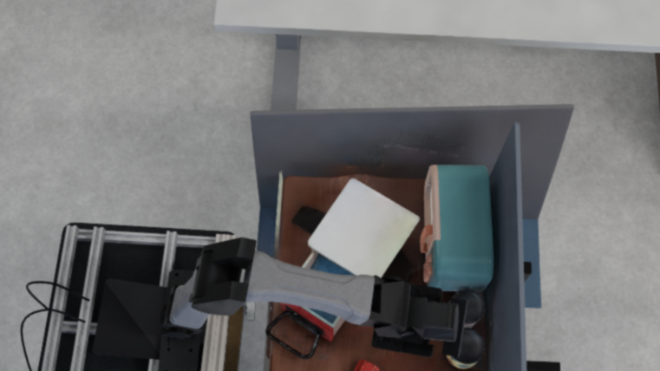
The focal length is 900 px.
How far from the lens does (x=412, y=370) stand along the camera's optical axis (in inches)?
64.73

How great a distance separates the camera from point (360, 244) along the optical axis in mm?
1627

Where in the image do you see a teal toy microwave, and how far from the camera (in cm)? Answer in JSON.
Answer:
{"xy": [460, 218], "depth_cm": 159.3}

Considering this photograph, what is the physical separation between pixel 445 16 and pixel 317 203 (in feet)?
1.539

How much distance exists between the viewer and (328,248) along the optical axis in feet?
5.328

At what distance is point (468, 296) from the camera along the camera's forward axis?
1.617 meters

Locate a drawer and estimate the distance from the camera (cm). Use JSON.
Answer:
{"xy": [327, 332], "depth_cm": 160.5}

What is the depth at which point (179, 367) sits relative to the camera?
162.2cm

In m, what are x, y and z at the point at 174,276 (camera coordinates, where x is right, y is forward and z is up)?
(-0.289, 1.683, -0.169)

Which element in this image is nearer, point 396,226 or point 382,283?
point 382,283

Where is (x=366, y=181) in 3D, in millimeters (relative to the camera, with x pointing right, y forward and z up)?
(72, 1779, 8)

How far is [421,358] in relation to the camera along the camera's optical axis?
1652 millimetres

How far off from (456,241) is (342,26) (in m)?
0.532

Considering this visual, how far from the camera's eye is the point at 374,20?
6.033 ft

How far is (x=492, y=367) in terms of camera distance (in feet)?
5.300

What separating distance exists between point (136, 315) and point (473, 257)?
2.056 ft

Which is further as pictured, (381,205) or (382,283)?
(381,205)

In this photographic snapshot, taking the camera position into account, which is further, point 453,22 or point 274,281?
point 453,22

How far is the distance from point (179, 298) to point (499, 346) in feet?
1.823
